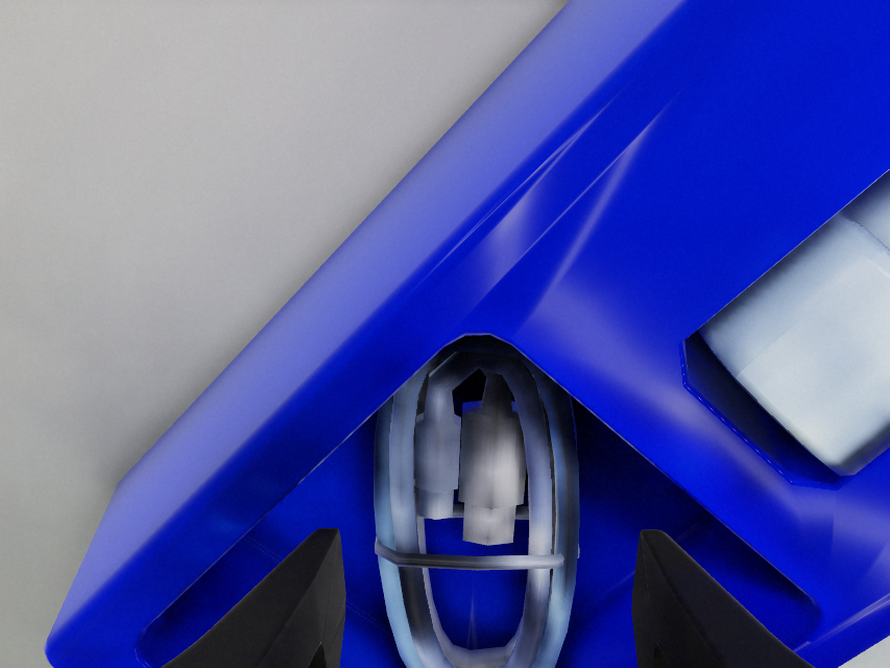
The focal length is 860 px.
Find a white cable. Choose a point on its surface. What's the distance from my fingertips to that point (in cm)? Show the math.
Where the fingertips would meet: pixel (489, 564), depth ≈ 11.6 cm
White cable: pixel (430, 436), depth ≈ 11.5 cm
Forward = object depth - fingertip depth = 11.5 - 11.6 = -0.1 cm
Right of the fingertips ≈ -0.8 cm
Down from the fingertips ≈ -1.7 cm
Distance = sqrt(forward^2 + right^2 + down^2) = sqrt((-0.1)^2 + (-0.8)^2 + (-1.7)^2) = 1.9 cm
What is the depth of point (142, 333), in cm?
12.3
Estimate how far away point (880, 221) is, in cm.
8.5
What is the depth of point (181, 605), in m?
0.119
